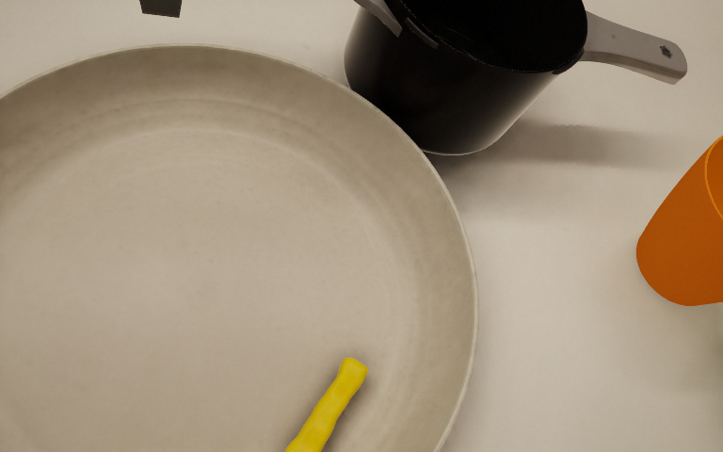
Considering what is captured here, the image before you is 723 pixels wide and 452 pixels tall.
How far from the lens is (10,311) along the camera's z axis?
0.285m

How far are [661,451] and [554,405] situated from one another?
5.8 centimetres

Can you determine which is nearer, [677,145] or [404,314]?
[404,314]

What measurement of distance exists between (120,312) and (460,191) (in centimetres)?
19.0

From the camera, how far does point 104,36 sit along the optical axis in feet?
1.208

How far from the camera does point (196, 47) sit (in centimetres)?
33.1

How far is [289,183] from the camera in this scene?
1.125 ft

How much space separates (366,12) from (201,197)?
0.409ft

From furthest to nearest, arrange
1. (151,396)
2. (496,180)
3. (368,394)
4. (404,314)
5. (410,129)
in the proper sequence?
(496,180), (410,129), (404,314), (368,394), (151,396)

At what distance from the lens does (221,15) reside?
0.392 meters

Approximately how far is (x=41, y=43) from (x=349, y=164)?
0.182 metres

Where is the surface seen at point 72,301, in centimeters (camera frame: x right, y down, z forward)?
(-13.0, 3.4, 29.1)

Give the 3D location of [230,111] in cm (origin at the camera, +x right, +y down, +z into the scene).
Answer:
(-7.1, -6.2, 35.1)

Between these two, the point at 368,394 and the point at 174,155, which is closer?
the point at 368,394

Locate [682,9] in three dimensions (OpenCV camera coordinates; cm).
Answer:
(24.0, -16.1, 48.6)

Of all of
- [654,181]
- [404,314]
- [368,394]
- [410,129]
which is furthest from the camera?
[654,181]

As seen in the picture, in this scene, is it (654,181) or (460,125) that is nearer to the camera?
(460,125)

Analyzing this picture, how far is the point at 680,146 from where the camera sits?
0.421 m

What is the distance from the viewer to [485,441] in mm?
306

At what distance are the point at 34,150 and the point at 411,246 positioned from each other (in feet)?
0.626

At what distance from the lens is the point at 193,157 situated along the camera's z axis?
0.338 m

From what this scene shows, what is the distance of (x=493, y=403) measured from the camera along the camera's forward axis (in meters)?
0.315

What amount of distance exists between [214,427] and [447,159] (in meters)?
0.195
